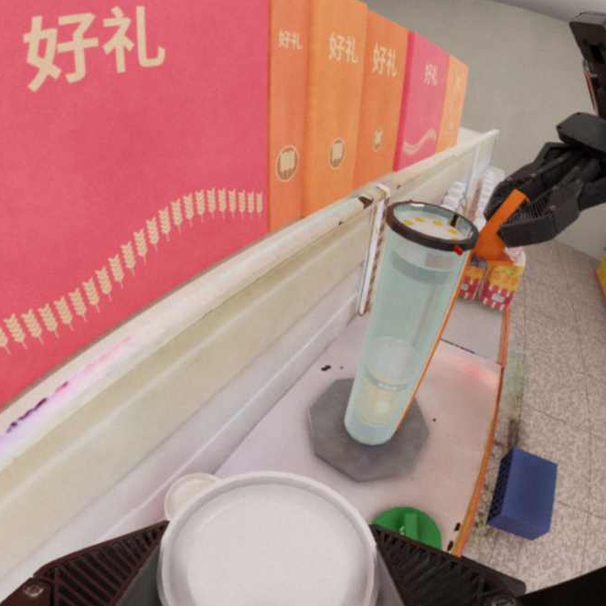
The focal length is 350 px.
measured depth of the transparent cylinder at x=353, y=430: 40.6 centimeters
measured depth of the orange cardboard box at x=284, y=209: 45.5 centimeters
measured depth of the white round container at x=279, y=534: 8.2 centimeters
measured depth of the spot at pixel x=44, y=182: 18.7 centimeters
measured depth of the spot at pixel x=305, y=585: 7.0 centimeters
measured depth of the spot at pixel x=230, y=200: 36.3 centimeters
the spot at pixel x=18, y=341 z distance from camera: 20.8 centimeters
